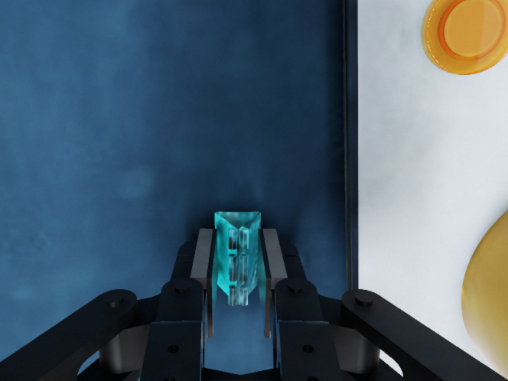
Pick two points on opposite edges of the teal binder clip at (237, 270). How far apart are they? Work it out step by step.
Actual span ~ 3.4 cm
Endpoints: (237, 212), (237, 304)
Apparent span = 304 - 212 = 92 px
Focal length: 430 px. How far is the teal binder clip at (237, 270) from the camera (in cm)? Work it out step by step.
Depth = focal length * actual span / apparent span = 430 * 3.4 / 92 = 15.9 cm
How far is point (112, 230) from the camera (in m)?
0.171
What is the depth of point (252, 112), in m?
0.157
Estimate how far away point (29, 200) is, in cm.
16.7
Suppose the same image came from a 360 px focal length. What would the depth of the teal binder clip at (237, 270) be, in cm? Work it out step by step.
Depth = focal length * actual span / apparent span = 360 * 3.4 / 92 = 13.3 cm
